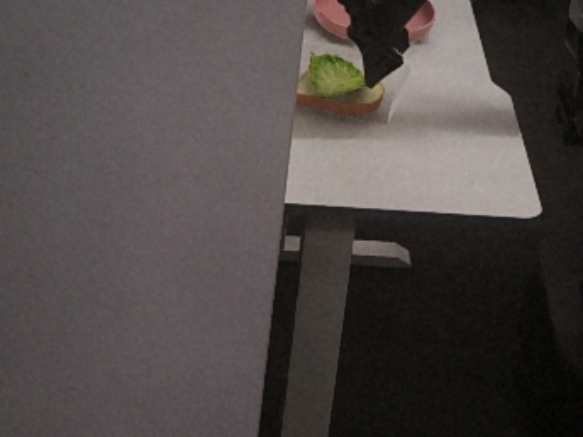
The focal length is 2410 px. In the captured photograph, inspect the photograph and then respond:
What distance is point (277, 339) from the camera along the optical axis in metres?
4.573

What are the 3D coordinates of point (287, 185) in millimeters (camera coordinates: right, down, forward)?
(-6, -49, 3565)

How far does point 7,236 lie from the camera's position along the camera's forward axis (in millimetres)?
3475

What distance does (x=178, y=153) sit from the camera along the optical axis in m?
3.424

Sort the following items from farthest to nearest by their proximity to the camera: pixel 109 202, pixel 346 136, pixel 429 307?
pixel 429 307 → pixel 346 136 → pixel 109 202

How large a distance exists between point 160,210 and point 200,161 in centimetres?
9.9

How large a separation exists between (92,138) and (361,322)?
4.449ft

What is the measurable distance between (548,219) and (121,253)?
5.783 ft

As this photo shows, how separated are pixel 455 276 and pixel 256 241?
4.545 feet

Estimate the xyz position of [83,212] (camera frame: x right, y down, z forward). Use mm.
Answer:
(-298, -9, 3463)

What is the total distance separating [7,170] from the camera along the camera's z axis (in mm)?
3420

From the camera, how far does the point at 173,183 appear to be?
135.79 inches

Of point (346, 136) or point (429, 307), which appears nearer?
point (346, 136)

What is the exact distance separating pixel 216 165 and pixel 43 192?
0.820 ft

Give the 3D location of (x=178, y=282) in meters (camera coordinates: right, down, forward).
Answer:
(-0.165, 0.093, 3.533)

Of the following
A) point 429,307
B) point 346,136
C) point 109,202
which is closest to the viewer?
point 109,202

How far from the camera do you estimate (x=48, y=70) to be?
10.972ft

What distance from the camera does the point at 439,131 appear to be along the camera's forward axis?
376.2 cm

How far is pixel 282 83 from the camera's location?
11.085 ft

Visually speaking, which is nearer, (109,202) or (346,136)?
(109,202)

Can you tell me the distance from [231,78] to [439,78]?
25.26 inches

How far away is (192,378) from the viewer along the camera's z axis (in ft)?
11.880

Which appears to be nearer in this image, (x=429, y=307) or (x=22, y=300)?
(x=22, y=300)
